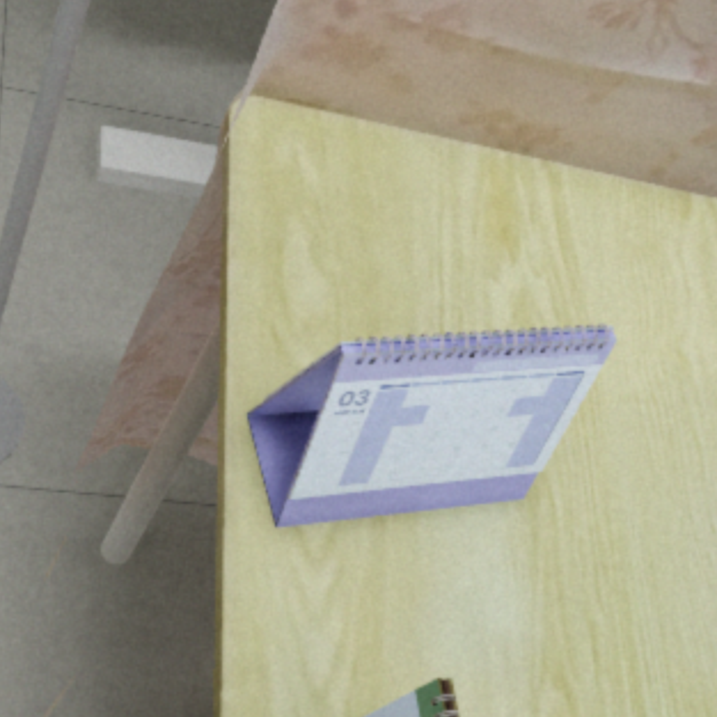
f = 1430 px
the purple desk calendar at pixel [473, 415] camera depth ... 916 mm.
closest between the surface at [10, 145] and the surface at [280, 576] ... The surface at [280, 576].
measured depth of the surface at [654, 665] ... 990 mm.
